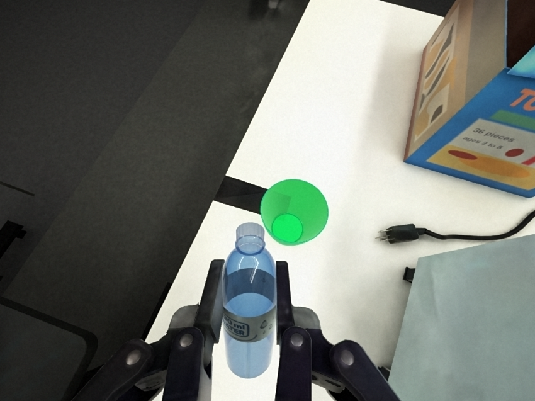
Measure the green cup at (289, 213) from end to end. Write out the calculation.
True size ≈ 8.2 cm
Edge pixels: (264, 226), (324, 196)
Apparent size = sqrt((324 - 264)^2 + (226 - 196)^2) = 67 px
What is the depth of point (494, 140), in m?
0.277
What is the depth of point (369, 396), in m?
0.072
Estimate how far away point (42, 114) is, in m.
1.312
